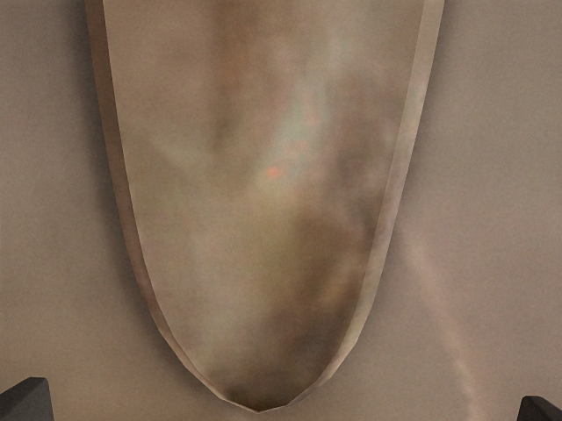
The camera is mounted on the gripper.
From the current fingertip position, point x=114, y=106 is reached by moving 0.028 m left, 0.047 m up and 0.020 m forward.
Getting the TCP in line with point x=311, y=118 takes 0.004 m right and 0.045 m up.
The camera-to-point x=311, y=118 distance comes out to 0.109 m.
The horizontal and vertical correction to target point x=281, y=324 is 0.001 m left and 0.004 m up.
